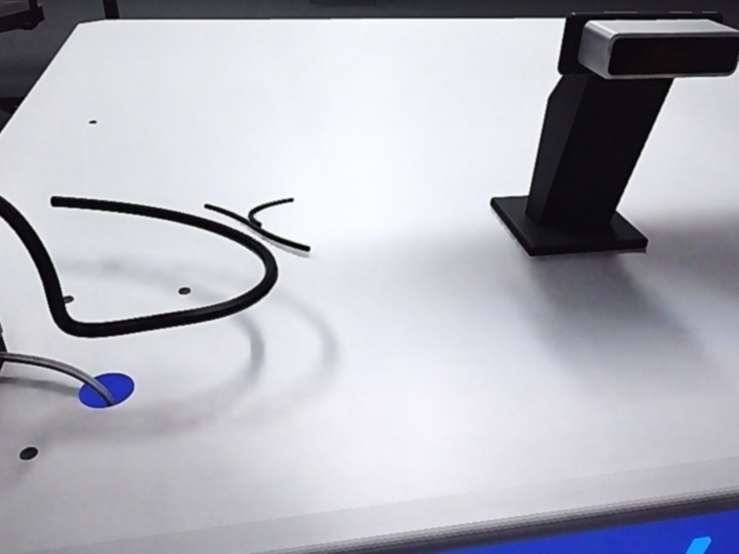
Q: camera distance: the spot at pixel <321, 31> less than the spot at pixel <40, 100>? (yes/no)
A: no
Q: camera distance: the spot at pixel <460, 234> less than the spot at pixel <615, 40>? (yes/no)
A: no
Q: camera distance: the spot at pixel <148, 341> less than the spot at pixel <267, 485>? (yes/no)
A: no
